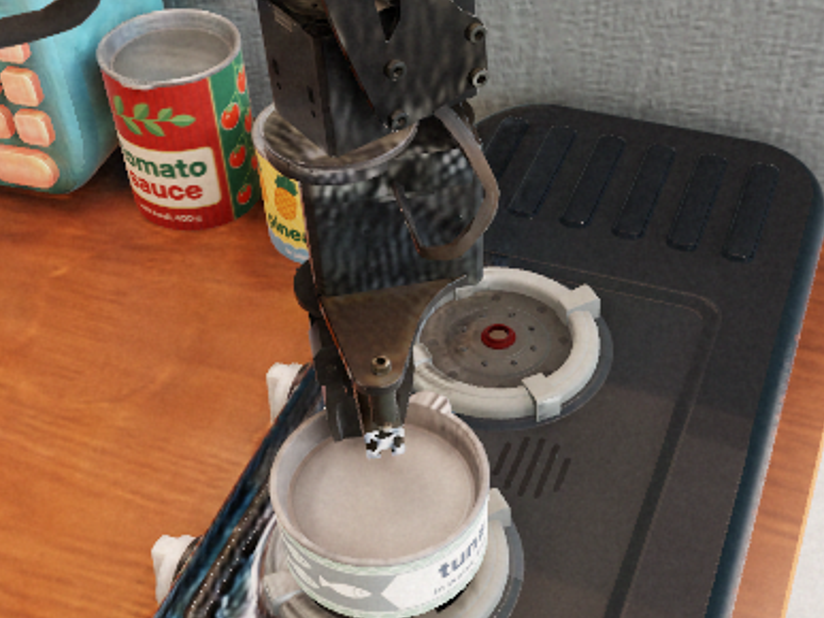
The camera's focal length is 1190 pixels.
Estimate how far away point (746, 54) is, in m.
0.54
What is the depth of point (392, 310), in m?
0.32
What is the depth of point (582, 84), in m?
0.58
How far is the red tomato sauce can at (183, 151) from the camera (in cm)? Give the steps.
True span ≈ 10.4 cm
Edges: (162, 10), (195, 230)
Apparent span = √((195 - 162)² + (230 - 10)²) = 222 px
Depth = focal length × true span / apparent span = 1190 × 10.4 / 222 = 55.7 cm
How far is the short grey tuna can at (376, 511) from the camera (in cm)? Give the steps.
True span ≈ 6.3 cm
Edges: (279, 530), (489, 490)
Apparent span = √((489 - 279)² + (530 - 490)²) = 214 px
Depth = focal length × true span / apparent span = 1190 × 6.3 / 214 = 35.0 cm
